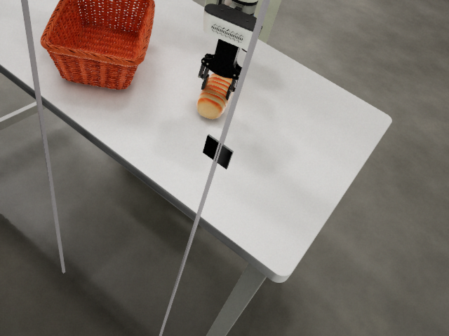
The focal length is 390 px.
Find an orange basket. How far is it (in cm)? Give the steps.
Location: (97, 68)
Opposite edges: (41, 44), (148, 44)
Size in pixels = 148 - 41 = 107 px
True size ≈ 19.7 cm
Distance from the camera = focal length × true size / size in pixels = 390 × 19.7 / 107 = 71.8 cm
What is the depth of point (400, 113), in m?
2.426
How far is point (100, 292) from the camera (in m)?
1.274
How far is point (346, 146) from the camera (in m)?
0.880
